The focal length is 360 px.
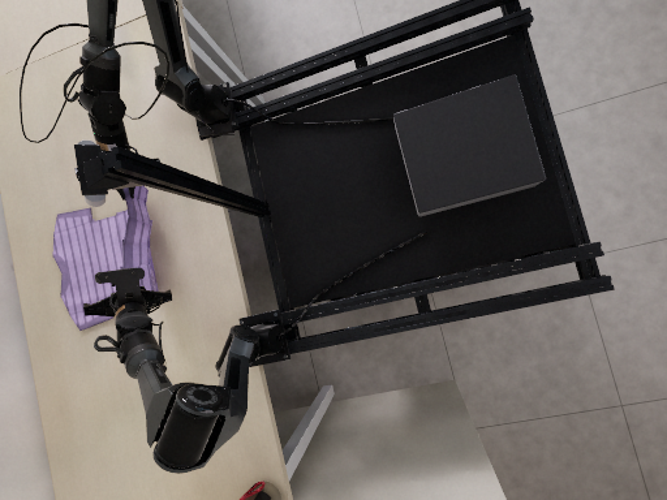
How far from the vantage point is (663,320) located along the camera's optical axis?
4.650 feet

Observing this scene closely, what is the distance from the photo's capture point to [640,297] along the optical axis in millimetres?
1435

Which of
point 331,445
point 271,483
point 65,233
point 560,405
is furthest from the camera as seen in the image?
point 560,405

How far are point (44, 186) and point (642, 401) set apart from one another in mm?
2238

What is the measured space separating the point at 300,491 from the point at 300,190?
0.820 m

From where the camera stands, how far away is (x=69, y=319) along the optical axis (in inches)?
41.05

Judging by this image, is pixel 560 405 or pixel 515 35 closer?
pixel 515 35

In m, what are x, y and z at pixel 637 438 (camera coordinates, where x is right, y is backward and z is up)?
(1.194, -1.423, -0.739)

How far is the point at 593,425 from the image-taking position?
57.23 inches

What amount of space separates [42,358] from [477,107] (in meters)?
1.339

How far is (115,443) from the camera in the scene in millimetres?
1003

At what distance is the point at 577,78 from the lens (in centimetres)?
149.9

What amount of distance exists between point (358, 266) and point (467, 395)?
3.340ft

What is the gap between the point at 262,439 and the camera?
0.923m

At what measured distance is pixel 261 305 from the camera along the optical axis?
173.4cm

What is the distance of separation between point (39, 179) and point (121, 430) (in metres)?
0.768

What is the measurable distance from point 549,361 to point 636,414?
0.365 m

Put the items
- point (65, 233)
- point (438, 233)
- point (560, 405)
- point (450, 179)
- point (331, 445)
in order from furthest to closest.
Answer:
point (560, 405) > point (331, 445) > point (65, 233) > point (438, 233) > point (450, 179)

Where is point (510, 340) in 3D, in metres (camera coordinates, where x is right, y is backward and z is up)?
(0.740, -1.521, -0.380)

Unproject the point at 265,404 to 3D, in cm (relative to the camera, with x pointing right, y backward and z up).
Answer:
(-17.4, -92.4, -39.3)

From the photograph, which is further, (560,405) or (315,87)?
(560,405)

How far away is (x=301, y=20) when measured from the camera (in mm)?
1734
